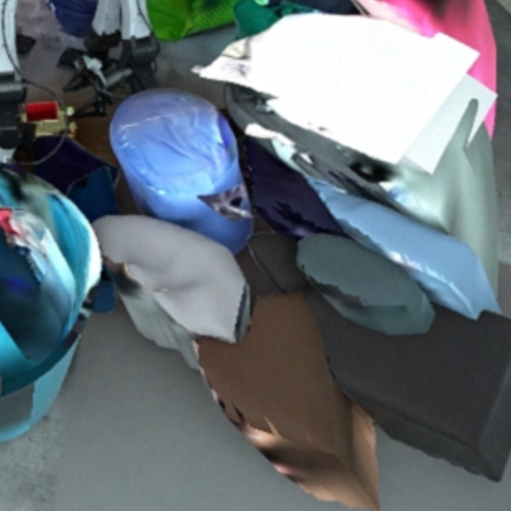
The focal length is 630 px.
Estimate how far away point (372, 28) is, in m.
1.398
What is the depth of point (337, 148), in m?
1.292
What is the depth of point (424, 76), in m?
1.370
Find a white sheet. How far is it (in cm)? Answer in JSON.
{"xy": [344, 96], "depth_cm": 123.2}
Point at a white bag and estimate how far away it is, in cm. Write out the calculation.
Position in the image: (170, 273)
Opposite edges: (126, 305), (230, 251)
Size in the image = sqrt((230 - 126)^2 + (305 - 251)^2) = 117 px
Physical size: about 23.6 cm
Distance = focal length * physical size / size in the image = 630 * 23.6 / 117 = 127.1 cm
